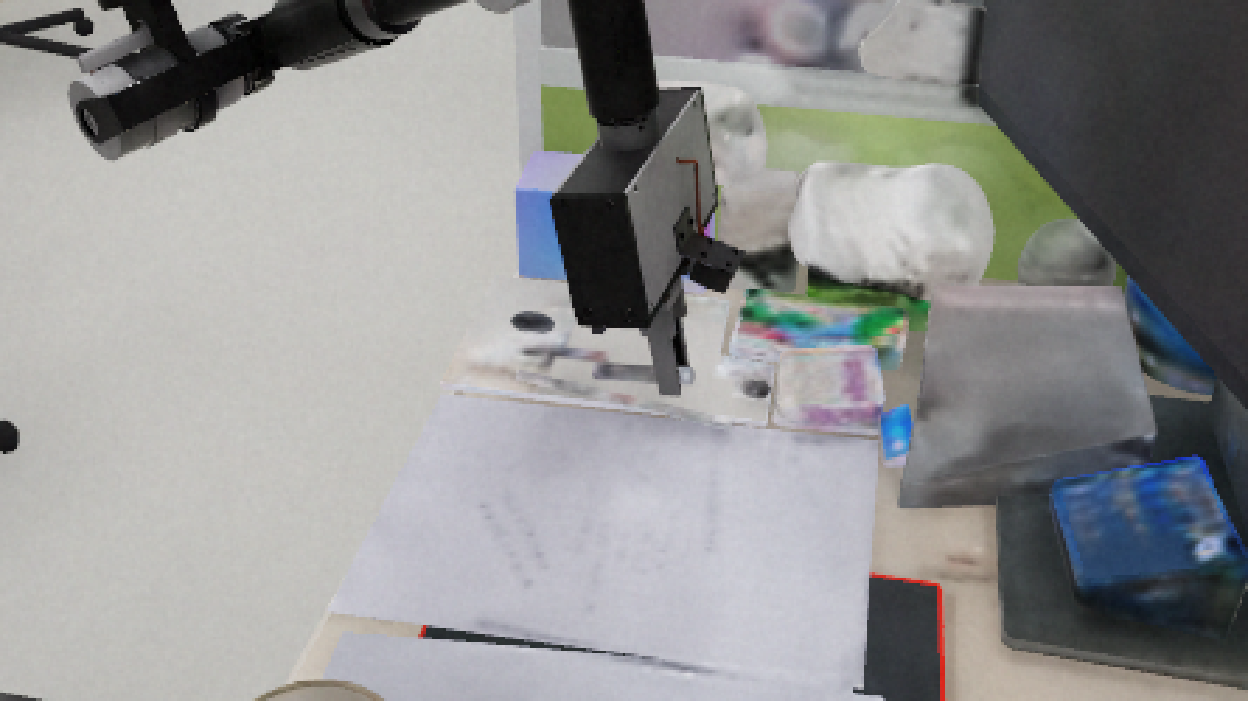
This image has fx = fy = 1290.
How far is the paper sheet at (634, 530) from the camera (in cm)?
77.9
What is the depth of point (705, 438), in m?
0.85
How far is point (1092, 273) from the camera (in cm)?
91.2
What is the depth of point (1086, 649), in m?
0.68
